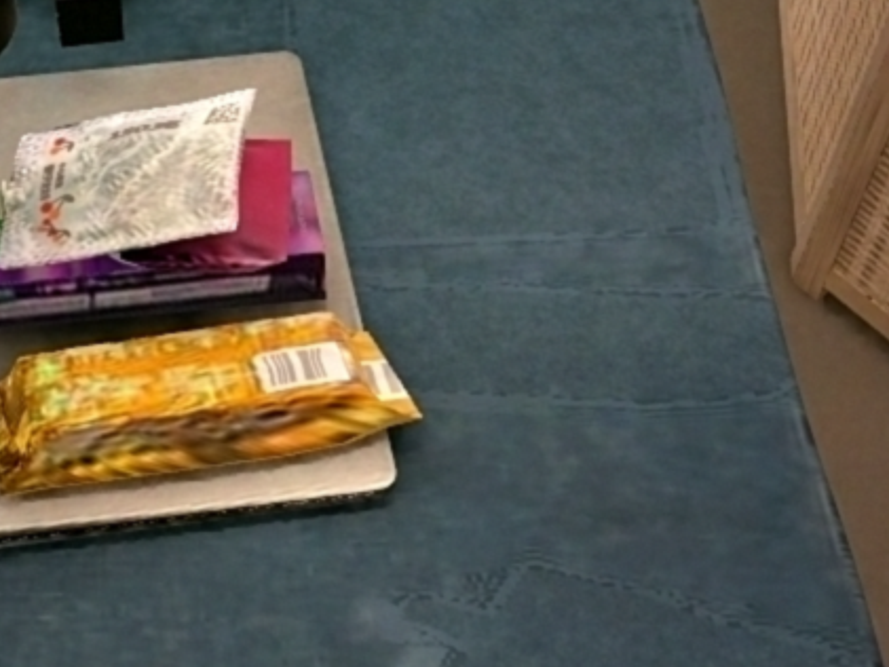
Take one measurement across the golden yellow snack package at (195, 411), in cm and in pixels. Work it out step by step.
Real size ≈ 6.6 cm
Opposite edges: (184, 331), (204, 468)
Size in the image = sqrt((204 - 184)^2 + (468 - 331)^2) = 138 px
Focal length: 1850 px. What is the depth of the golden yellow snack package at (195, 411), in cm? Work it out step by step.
Distance from the camera = focal length * real size / size in the image = 1850 * 6.6 / 138 = 88.5 cm
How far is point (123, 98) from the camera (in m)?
1.038
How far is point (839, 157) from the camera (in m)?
1.791
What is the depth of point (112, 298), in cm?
92.5
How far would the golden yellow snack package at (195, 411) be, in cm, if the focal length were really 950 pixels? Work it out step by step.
Distance from the camera = focal length * real size / size in the image = 950 * 6.6 / 138 = 45.4 cm
